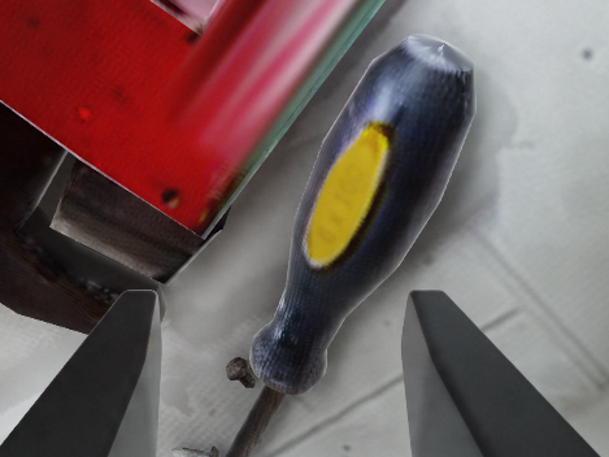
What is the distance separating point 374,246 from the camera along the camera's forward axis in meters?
0.192

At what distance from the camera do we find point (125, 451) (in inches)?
3.44

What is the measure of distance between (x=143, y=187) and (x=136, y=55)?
0.098 feet

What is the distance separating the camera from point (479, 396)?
0.294 feet

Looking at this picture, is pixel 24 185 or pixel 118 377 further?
pixel 24 185

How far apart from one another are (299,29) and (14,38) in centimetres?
5.8

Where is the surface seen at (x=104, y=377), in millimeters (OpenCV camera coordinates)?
(-20, 15, 90)

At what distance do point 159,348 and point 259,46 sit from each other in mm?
84

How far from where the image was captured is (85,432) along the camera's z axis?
8.2 cm

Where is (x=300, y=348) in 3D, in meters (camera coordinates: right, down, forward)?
(-0.001, 0.029, 0.217)

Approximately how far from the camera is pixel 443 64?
0.574ft

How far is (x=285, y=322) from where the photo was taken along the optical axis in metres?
0.216

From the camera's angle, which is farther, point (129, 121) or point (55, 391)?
point (129, 121)

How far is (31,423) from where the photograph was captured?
0.083 metres

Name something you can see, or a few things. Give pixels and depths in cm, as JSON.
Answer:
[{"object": "red pipe wrench", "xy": [183, 73], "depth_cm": 17.9}, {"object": "dark blue screwdriver", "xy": [400, 175], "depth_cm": 18.2}]

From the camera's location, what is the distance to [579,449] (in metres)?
0.083

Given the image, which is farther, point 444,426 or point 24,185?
point 24,185

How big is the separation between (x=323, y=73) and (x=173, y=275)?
0.209 ft
